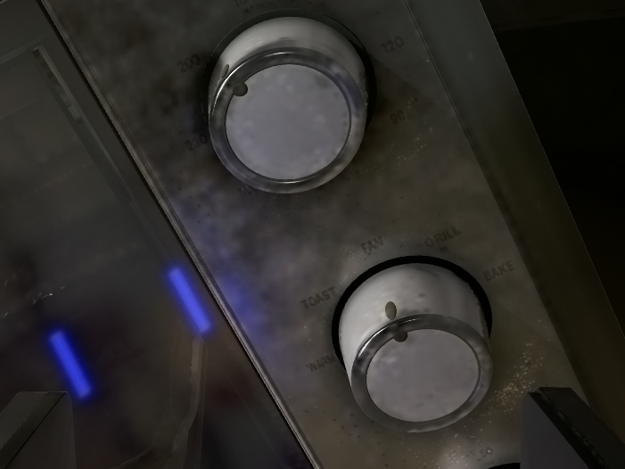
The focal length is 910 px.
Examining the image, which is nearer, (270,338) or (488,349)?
(488,349)

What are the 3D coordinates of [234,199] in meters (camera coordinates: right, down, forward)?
(-0.019, -0.008, 0.214)

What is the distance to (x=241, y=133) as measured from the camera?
0.19m

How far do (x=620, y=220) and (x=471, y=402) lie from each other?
1.026 ft

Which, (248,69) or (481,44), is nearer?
(248,69)

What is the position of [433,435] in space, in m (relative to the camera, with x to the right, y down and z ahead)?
(0.031, 0.052, 0.236)

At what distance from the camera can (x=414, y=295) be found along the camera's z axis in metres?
0.21

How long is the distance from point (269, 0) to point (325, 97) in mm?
30

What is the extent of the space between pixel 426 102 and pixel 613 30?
28.0cm

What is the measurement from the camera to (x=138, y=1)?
198 millimetres

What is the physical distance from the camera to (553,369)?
0.755ft

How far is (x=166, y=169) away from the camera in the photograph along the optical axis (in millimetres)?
211

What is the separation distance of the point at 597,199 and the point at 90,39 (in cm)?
38.3

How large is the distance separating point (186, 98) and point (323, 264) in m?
0.05

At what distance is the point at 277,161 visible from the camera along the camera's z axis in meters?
0.19

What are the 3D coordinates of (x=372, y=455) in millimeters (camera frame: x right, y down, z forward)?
(16, 58, 238)

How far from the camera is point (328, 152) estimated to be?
7.41 inches

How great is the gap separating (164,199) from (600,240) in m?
0.33

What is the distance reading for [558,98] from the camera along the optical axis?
506mm

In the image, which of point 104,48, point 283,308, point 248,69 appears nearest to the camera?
point 248,69

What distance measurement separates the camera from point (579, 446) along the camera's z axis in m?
0.11

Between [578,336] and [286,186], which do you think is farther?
[578,336]

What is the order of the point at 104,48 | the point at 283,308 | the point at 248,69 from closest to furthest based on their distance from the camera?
the point at 248,69, the point at 104,48, the point at 283,308
